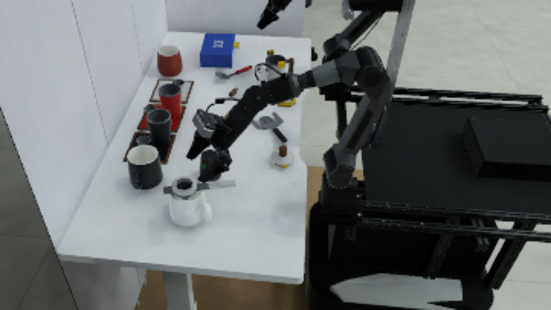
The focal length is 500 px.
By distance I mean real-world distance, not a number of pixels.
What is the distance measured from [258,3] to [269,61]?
38.5cm

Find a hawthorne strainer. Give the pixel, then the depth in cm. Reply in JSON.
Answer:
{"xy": [266, 119], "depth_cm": 160.6}

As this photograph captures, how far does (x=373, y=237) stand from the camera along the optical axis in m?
1.724

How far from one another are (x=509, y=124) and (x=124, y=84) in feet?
4.002

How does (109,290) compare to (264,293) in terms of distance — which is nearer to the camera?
(109,290)

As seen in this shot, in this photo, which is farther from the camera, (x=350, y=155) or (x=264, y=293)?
(x=264, y=293)

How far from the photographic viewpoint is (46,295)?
1.914m

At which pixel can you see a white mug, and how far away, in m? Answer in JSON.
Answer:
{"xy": [193, 213], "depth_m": 1.217}

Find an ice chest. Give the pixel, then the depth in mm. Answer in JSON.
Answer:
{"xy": [219, 49], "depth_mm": 1858}

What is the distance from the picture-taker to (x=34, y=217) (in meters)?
2.231

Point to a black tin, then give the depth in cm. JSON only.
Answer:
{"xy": [164, 116], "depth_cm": 147.7}

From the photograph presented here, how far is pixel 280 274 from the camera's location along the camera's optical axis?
1148 mm

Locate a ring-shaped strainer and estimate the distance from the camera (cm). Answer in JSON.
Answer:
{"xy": [234, 184], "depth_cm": 123.4}

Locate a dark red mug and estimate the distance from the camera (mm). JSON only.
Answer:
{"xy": [170, 54], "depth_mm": 1823}

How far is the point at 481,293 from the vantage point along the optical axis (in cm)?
177.0

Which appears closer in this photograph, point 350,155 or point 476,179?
point 350,155

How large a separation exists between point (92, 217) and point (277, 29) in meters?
1.174

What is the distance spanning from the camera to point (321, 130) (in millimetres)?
2848

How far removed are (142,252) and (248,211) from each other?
29.0 centimetres

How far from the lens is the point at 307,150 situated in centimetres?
270.6

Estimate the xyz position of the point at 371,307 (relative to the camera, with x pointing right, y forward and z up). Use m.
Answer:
(0.329, 1.737, -0.526)

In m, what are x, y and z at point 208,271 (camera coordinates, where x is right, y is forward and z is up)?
(-0.157, 1.152, -0.272)

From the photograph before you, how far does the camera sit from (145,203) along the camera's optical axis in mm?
1299
